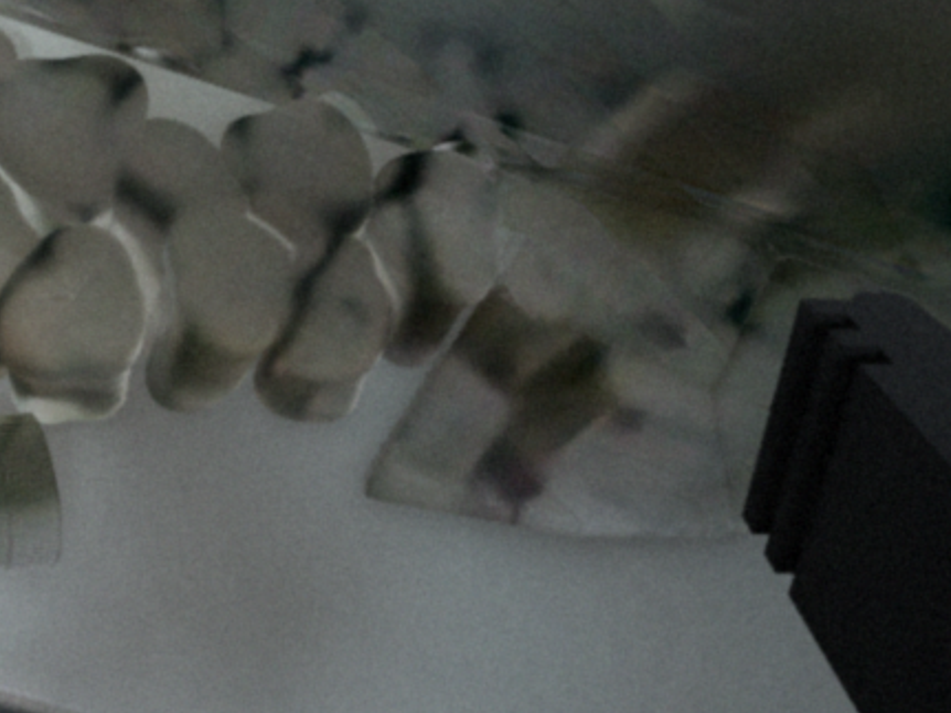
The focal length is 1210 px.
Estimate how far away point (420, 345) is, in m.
0.476
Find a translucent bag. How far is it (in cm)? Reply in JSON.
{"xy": [484, 447], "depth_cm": 46.6}
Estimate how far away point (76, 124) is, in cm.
42.6
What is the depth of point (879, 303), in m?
0.073
